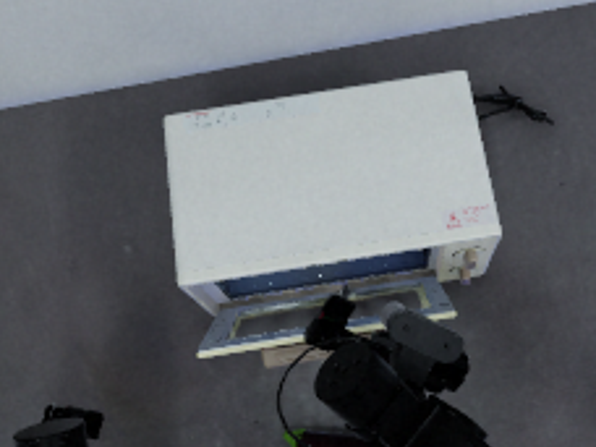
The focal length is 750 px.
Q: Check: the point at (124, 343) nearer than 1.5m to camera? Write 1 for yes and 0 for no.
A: 1
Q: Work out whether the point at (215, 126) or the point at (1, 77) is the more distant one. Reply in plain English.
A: Looks like the point at (1, 77).
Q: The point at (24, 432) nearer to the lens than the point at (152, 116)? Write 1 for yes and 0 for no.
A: 1
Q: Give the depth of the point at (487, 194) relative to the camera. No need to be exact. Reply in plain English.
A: The camera is 0.81m from the point at (487, 194).
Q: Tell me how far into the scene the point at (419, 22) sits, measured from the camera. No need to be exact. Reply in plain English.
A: Maybe 1.10m.
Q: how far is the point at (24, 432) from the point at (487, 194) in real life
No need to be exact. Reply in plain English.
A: approx 0.53m
